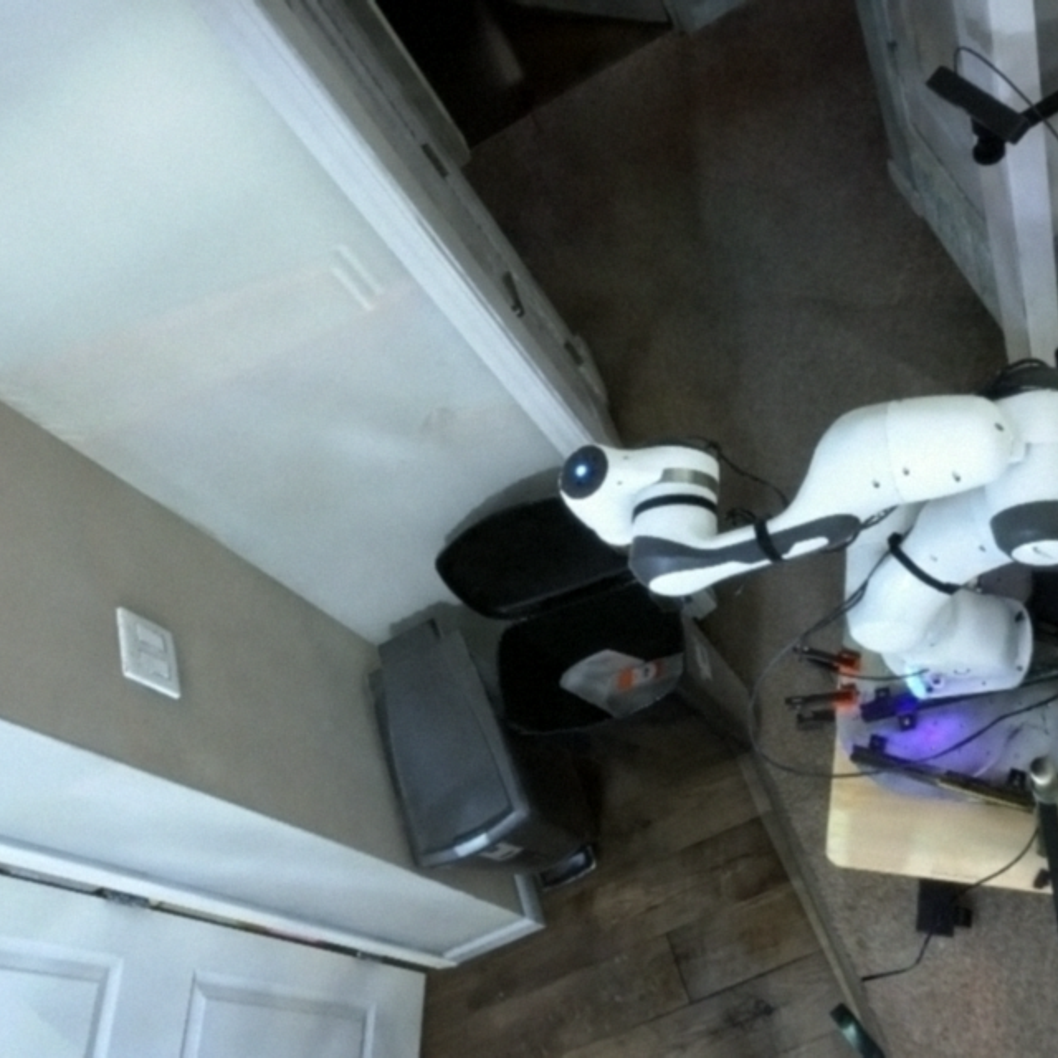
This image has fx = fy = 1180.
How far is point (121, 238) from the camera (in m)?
1.56
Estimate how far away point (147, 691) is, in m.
1.72
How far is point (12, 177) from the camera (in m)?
1.45
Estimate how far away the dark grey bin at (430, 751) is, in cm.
250.5
